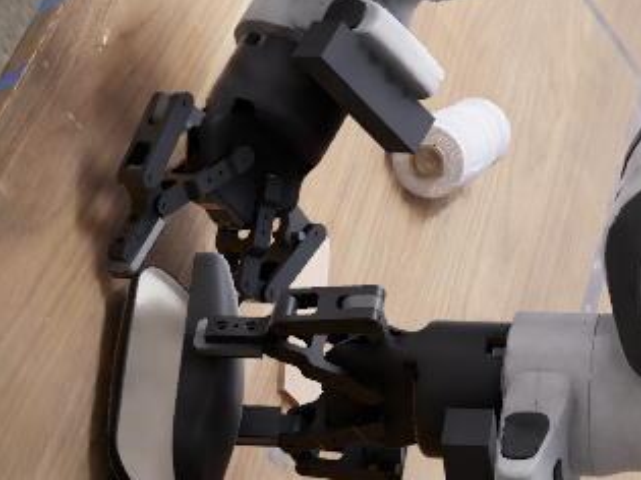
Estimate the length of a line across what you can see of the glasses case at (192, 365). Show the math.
Actual size ≈ 7.1 cm
Opposite edges: (114, 365), (245, 365)
Size in the image = 245 - 114 = 131 px
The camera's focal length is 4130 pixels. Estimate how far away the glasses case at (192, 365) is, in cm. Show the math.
Distance = focal length × actual size / size in the image = 4130 × 7.1 / 131 = 223.8 cm
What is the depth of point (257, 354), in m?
2.210
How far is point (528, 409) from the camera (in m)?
2.172
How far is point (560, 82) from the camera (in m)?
2.962
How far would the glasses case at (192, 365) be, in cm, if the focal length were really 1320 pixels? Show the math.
Distance = focal length × actual size / size in the image = 1320 × 7.1 / 131 = 71.5 cm
